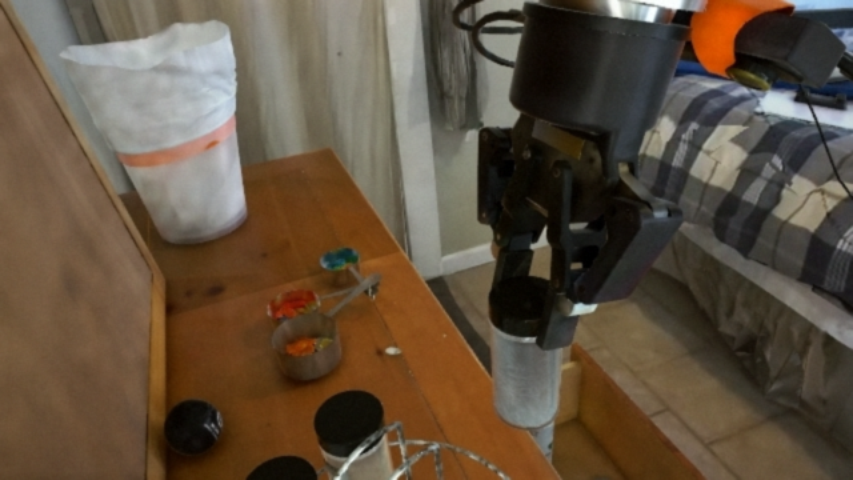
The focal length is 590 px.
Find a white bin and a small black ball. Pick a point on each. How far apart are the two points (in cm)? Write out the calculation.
White bin: at (136, 86), depth ≈ 86.9 cm
Small black ball: at (187, 431), depth ≈ 62.7 cm
Difference in the image plane ≈ 46.0 cm
Depth difference = 86.9 − 62.7 = 24.2 cm
Straight-line distance = √(difference in the image plane² + depth difference²) = √(46.0² + 24.2²) = 52.0 cm
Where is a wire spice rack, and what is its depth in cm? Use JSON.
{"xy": [504, 476], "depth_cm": 39.7}
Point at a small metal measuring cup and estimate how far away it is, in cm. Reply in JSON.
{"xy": [355, 272], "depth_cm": 87.4}
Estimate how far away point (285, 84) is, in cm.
170.5
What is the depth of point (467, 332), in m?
2.093
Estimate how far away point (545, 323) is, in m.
0.322
